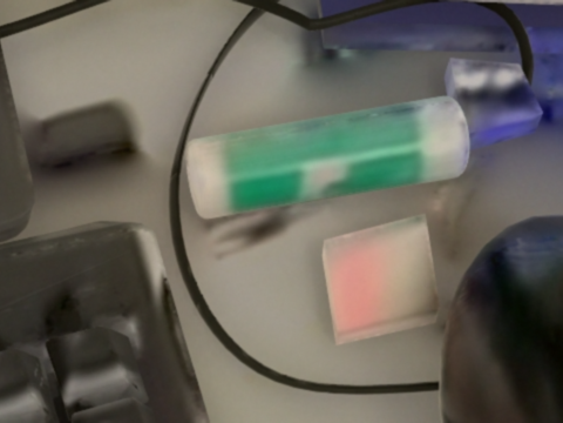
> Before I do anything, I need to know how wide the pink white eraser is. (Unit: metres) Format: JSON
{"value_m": 0.026}
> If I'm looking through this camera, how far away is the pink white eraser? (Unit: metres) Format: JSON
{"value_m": 0.239}
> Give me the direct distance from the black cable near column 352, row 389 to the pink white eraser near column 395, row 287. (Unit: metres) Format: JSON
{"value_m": 0.028}
